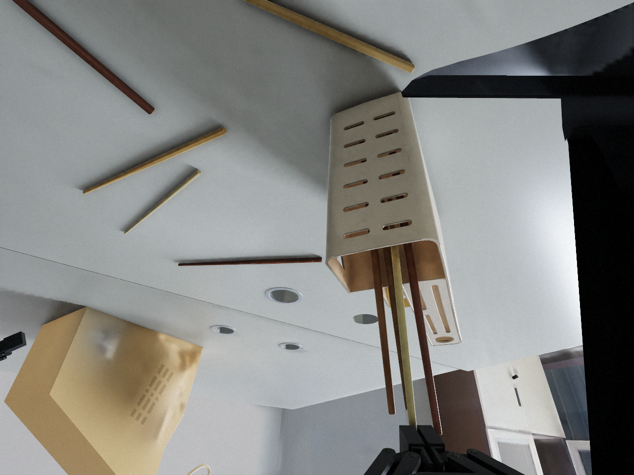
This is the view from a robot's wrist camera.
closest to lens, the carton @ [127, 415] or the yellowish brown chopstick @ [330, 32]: yellowish brown chopstick
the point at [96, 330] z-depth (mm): 757
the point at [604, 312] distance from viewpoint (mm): 14
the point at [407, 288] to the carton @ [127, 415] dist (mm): 797
